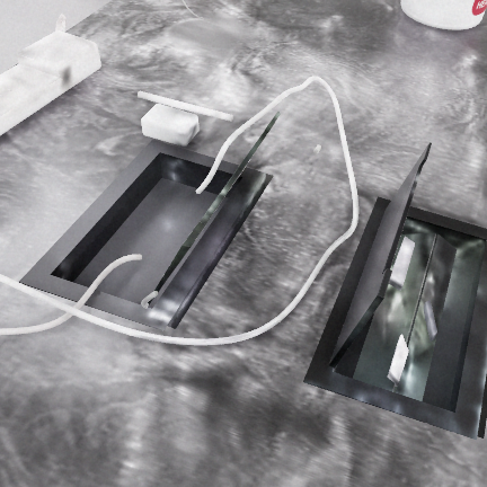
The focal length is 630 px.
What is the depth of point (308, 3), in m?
0.925
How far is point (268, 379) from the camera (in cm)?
45.7
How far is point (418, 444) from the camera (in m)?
0.433
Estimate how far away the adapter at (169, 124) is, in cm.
61.9
